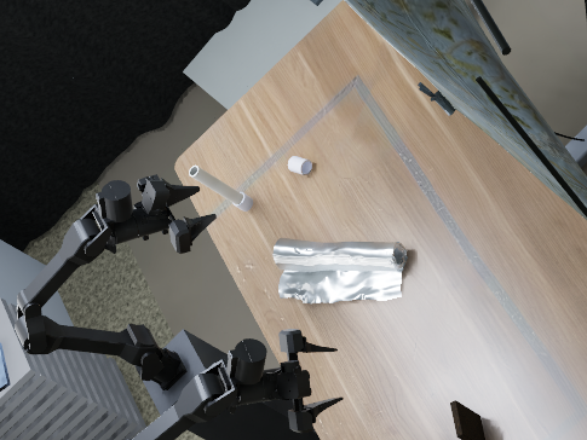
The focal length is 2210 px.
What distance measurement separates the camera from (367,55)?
15.418ft

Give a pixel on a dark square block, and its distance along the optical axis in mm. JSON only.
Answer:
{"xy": [466, 427], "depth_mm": 4046}

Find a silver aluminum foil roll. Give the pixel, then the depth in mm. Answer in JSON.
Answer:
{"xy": [311, 264], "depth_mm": 4504}

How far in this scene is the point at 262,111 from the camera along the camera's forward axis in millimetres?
4828

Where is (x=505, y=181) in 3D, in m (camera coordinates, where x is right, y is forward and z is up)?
(0.413, 4.319, 0.074)

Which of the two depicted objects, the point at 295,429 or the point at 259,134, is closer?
the point at 295,429

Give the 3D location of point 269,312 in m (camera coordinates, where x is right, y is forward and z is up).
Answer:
(-0.050, 4.565, -0.192)

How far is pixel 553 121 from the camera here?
18.173ft

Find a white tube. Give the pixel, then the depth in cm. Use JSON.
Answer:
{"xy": [223, 189], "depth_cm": 466.2}

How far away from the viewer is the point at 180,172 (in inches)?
193.30

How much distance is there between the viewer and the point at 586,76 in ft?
18.156

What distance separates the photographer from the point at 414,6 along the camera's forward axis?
4.471m

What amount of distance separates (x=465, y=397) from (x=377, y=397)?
20.9 cm

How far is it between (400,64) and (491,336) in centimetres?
72.2

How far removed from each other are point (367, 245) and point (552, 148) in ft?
1.437

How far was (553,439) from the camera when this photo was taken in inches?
157.36

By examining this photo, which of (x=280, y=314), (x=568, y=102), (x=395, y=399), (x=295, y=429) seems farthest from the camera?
(x=568, y=102)

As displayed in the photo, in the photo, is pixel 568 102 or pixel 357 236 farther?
pixel 568 102

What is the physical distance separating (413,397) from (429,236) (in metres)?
0.342

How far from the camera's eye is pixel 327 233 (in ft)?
14.946
